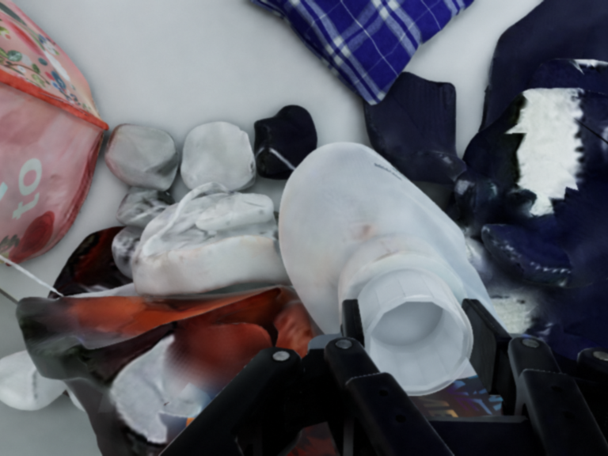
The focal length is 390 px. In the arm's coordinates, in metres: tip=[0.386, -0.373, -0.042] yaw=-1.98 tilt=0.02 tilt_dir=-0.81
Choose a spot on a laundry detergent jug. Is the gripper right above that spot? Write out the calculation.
Laundry detergent jug: pixel (366, 224)
Going straight down, the gripper lands at: (401, 305)
Offset right in the image ≈ -0.014 m
Offset up in the image ≈ 0.032 m
Image right, in the arm's axes = (cos(yaw), sin(yaw)) = (cos(-1.98), sin(-1.98)) = (-0.398, -0.917)
Image up, in the arm's axes = (-sin(yaw), cos(yaw)) = (0.917, -0.398)
Move = offset right × image right + offset up × image up = -0.014 × (-0.398, -0.917) + 0.032 × (0.917, -0.398) = (0.035, 0.000) m
New position = tip + move = (0.386, -0.373) + (0.035, 0.000) = (0.421, -0.373) m
Distance to move = √(0.035² + 0.000²) = 0.035 m
Lined up (within 0.02 m)? 0.035 ≥ 0.02, so no
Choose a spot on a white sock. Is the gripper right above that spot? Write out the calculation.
White sock: pixel (234, 163)
Going straight down, the gripper lands at: (401, 305)
Offset right in the image ≈ -0.139 m
Offset up in the image ≈ 0.054 m
Image right, in the arm's axes = (cos(yaw), sin(yaw)) = (cos(-1.98), sin(-1.98)) = (-0.398, -0.917)
Image up, in the arm's axes = (-sin(yaw), cos(yaw)) = (0.917, -0.398)
Move = offset right × image right + offset up × image up = -0.139 × (-0.398, -0.917) + 0.054 × (0.917, -0.398) = (0.105, 0.106) m
New position = tip + move = (0.386, -0.373) + (0.105, 0.106) = (0.491, -0.267) m
Distance to move = √(0.105² + 0.106²) = 0.149 m
Lined up (within 0.02 m)? 0.149 ≥ 0.02, so no
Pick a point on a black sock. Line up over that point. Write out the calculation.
Black sock: pixel (283, 131)
Going straight down, the gripper lands at: (401, 305)
Offset right in the image ≈ -0.085 m
Offset up in the image ≈ 0.088 m
Image right, in the arm's axes = (cos(yaw), sin(yaw)) = (cos(-1.98), sin(-1.98)) = (-0.398, -0.917)
Image up, in the arm's axes = (-sin(yaw), cos(yaw)) = (0.917, -0.398)
Move = offset right × image right + offset up × image up = -0.085 × (-0.398, -0.917) + 0.088 × (0.917, -0.398) = (0.115, 0.043) m
New position = tip + move = (0.386, -0.373) + (0.115, 0.043) = (0.501, -0.330) m
Distance to move = √(0.115² + 0.043²) = 0.123 m
Lined up before moving (within 0.02 m)? 0.123 ≥ 0.02, so no
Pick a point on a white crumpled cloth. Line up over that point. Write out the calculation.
White crumpled cloth: pixel (225, 233)
Going straight down, the gripper lands at: (401, 305)
Offset right in the image ≈ -0.125 m
Offset up in the image ≈ -0.002 m
Image right, in the arm's axes = (cos(yaw), sin(yaw)) = (cos(-1.98), sin(-1.98)) = (-0.398, -0.917)
Image up, in the arm's axes = (-sin(yaw), cos(yaw)) = (0.917, -0.398)
Move = offset right × image right + offset up × image up = -0.125 × (-0.398, -0.917) + (-0.002) × (0.917, -0.398) = (0.048, 0.115) m
New position = tip + move = (0.386, -0.373) + (0.048, 0.115) = (0.434, -0.258) m
Distance to move = √(0.048² + 0.115²) = 0.125 m
Lined up before moving (within 0.02 m)? 0.125 ≥ 0.02, so no
